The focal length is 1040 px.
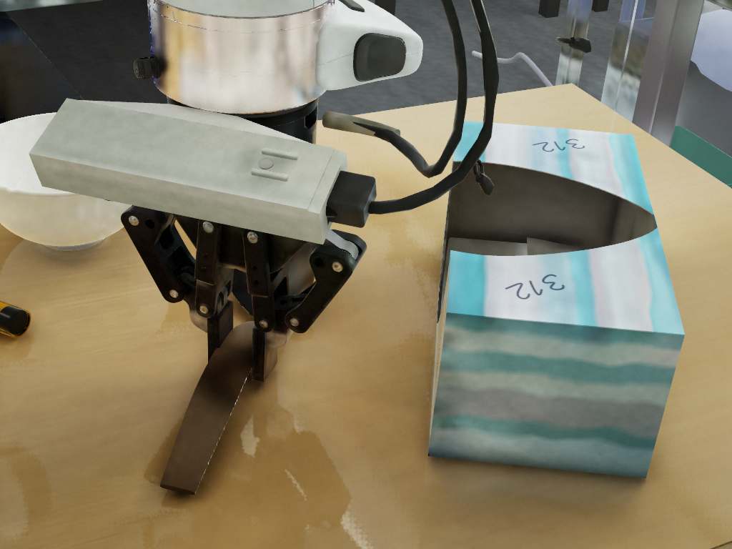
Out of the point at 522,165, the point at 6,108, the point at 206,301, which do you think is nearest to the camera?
the point at 206,301

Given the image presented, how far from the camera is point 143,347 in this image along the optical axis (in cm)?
63.0

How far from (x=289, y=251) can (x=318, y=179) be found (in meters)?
0.12

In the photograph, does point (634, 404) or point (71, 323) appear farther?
point (71, 323)

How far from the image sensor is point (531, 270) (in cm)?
54.5

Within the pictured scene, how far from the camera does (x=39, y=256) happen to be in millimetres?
708

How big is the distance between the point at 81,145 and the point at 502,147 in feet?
0.99

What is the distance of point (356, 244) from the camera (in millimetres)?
553

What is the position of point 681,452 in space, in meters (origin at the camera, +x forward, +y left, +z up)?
(0.575, -0.175, -0.099)

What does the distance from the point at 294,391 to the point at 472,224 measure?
0.21 metres

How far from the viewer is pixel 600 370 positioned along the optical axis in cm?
52.0

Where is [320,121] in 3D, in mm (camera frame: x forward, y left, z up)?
(913, 40, 135)

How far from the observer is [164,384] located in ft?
1.97

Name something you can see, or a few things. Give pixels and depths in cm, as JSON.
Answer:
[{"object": "dark spoon", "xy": [190, 440], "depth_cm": 54.6}]

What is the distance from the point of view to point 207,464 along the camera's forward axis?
21.15 inches

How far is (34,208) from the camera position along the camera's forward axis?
0.66 m

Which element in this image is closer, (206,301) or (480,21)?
(480,21)

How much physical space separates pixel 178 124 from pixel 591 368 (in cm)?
23.5
